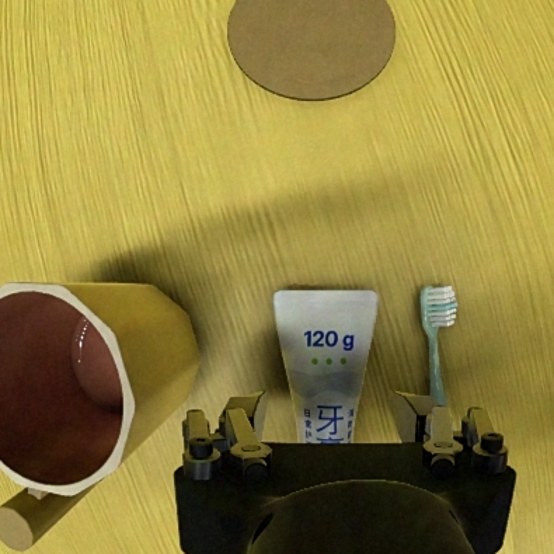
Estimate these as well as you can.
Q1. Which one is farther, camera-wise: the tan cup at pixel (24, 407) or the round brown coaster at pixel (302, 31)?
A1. the round brown coaster

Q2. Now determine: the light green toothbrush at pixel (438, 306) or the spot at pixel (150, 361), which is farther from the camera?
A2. the light green toothbrush at pixel (438, 306)

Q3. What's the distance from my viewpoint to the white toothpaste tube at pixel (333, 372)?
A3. 21.7 centimeters

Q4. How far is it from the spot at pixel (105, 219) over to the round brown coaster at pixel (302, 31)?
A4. 15.9 centimeters

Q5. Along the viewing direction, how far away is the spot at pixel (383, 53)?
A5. 24.6 centimeters

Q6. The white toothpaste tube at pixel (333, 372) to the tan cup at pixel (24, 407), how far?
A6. 14.9 centimeters

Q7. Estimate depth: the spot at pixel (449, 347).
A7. 24.4 centimeters

